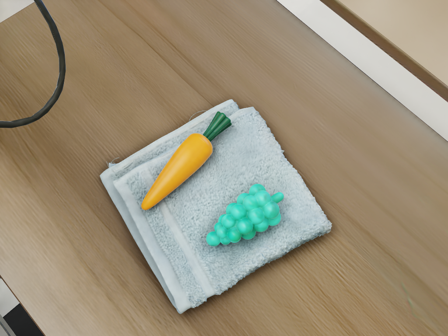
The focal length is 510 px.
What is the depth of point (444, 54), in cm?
46.8
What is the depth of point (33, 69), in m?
0.605
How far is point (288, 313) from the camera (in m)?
0.497
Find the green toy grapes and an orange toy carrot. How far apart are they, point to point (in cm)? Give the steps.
Green toy grapes: at (249, 212), depth ≈ 48.1 cm
Orange toy carrot: at (196, 158), depth ≈ 51.4 cm
Gap across the image ≈ 7.3 cm
Depth gap = 51.4 − 48.1 = 3.3 cm
Straight-line distance = √(gap across the image² + depth gap²) = √(7.3² + 3.3²) = 8.0 cm
